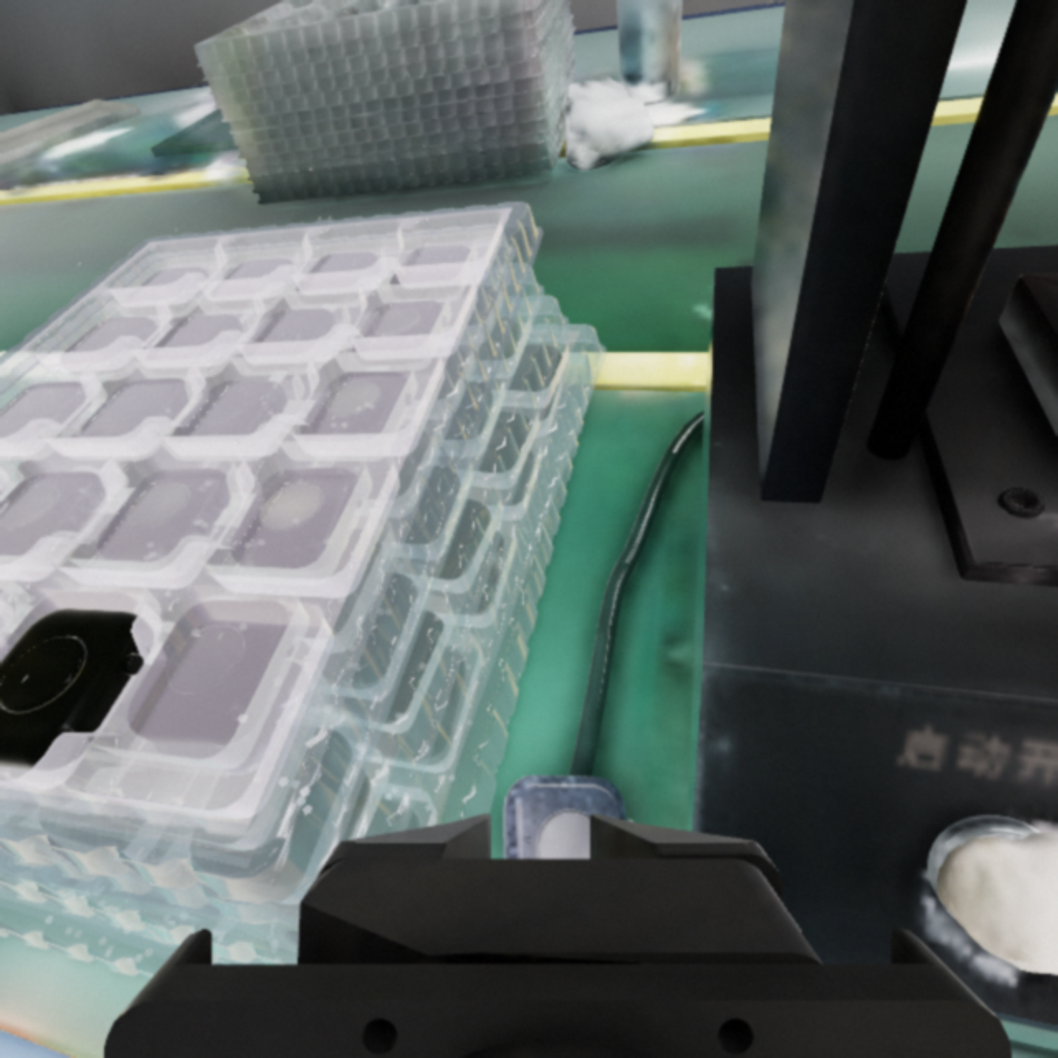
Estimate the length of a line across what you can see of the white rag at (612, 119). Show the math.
Actual size ~ 8.2 cm
Edge pixels: (565, 130), (646, 112)
Size in pixels = sqrt((646 - 565)**2 + (130 - 112)**2) = 83 px
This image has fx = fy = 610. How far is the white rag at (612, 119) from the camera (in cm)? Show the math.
Depth = focal length * actual size / size in pixels = 610 * 8.2 / 83 = 60.3 cm
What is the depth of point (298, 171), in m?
0.638
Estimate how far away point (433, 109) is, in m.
0.574
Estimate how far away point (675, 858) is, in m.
0.096
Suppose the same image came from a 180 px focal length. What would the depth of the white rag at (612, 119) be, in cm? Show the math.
Depth = focal length * actual size / size in pixels = 180 * 8.2 / 83 = 17.8 cm
